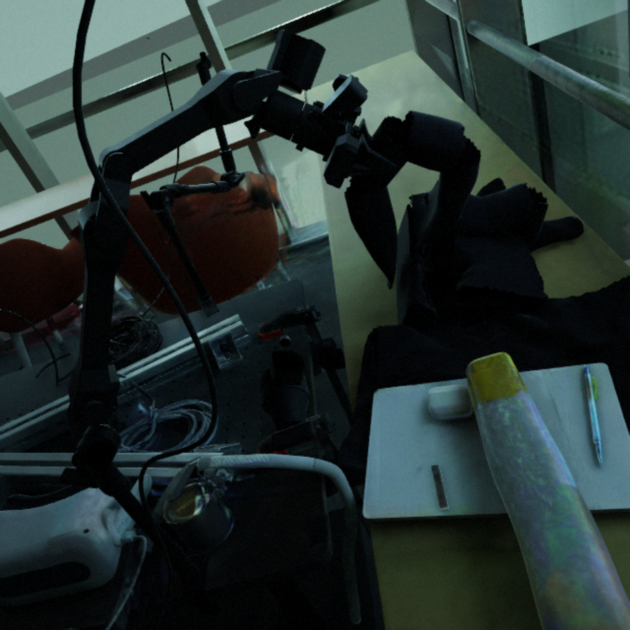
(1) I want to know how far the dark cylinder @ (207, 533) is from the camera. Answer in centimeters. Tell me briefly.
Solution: 67.1 centimeters or so.
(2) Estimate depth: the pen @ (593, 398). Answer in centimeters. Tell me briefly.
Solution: About 68.0 centimeters from the camera.
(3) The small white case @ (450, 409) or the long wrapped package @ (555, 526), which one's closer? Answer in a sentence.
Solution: The long wrapped package sits closer.
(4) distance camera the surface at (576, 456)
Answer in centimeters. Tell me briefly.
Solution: Depth: 64.2 centimeters.
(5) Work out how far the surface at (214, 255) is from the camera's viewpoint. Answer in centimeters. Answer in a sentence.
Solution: It's about 200.2 centimeters away.
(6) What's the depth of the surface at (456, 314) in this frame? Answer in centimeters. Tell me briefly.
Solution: Somewhere near 90.4 centimeters.
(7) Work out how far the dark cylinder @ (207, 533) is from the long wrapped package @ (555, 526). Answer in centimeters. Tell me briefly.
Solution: Close to 37.5 centimeters.
